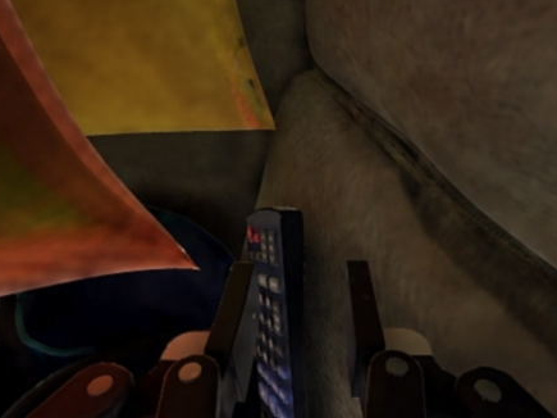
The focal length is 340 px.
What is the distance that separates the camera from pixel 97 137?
0.827 feet

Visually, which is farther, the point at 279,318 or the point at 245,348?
the point at 279,318

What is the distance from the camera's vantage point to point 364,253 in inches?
5.61

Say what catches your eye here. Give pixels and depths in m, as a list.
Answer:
- remote (284,225): 0.131 m

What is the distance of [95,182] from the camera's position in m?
0.07

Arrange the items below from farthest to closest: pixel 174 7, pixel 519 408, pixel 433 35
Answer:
pixel 174 7 → pixel 433 35 → pixel 519 408

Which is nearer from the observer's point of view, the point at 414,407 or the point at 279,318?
the point at 414,407

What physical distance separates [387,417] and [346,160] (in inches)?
4.93

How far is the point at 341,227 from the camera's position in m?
0.15

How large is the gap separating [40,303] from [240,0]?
0.21 m

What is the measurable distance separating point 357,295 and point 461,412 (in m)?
0.04

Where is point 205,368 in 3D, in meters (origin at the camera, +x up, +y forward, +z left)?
(-0.036, 0.076, 0.016)

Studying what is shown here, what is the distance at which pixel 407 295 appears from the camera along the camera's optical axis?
126mm

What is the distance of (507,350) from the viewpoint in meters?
0.10

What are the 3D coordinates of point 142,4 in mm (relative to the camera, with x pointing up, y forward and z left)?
(68, 130, 44)

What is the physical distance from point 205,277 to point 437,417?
189 millimetres

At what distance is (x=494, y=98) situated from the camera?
0.07 m

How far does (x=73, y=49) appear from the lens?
13.7 cm
